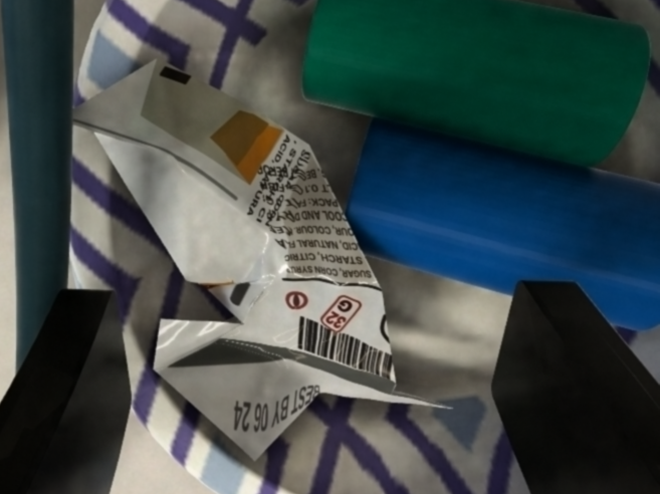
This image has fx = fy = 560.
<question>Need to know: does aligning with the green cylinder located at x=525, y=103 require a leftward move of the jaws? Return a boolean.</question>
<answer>False</answer>
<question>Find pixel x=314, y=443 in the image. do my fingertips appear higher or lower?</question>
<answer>Higher.</answer>
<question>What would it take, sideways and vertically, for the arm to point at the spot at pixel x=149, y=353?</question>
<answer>Left by 3.3 centimeters, down by 2.8 centimeters.</answer>
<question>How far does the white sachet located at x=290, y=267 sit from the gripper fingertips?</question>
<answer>Approximately 2.8 centimeters.</answer>
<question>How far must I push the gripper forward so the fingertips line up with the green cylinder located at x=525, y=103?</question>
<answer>Approximately 3.1 centimeters.</answer>
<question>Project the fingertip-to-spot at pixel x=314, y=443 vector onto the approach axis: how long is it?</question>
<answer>Approximately 2.2 centimeters.</answer>
